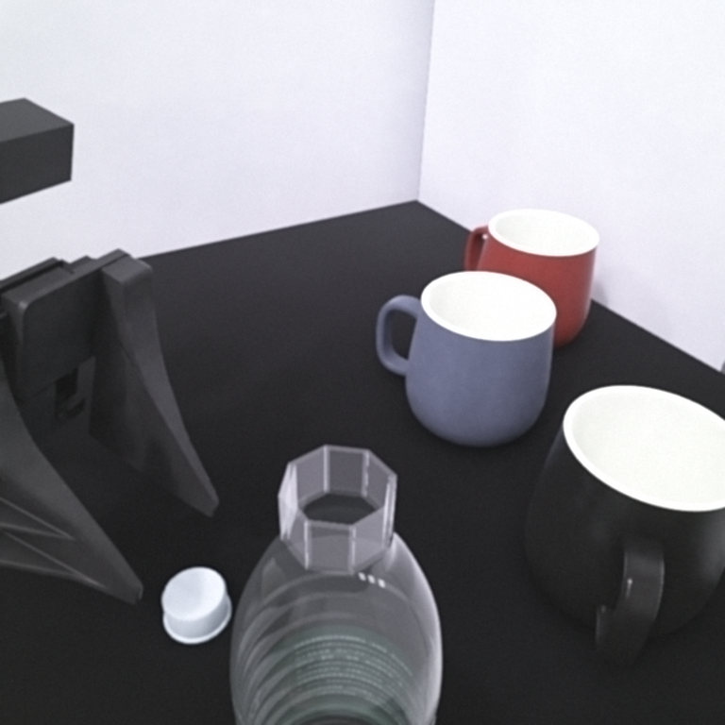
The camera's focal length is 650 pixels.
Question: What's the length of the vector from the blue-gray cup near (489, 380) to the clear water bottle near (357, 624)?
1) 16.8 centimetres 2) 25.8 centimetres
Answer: 2

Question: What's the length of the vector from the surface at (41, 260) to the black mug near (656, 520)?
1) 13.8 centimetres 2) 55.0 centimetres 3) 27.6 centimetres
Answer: 2

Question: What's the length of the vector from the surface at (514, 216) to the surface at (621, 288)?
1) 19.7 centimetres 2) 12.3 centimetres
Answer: 2

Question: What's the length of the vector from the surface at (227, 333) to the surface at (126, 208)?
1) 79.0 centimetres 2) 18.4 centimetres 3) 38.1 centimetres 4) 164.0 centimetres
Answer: 2

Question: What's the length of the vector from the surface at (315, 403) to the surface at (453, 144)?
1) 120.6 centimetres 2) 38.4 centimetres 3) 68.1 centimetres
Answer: 2

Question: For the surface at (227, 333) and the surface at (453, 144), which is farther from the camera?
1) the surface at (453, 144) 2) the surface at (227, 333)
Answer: 1

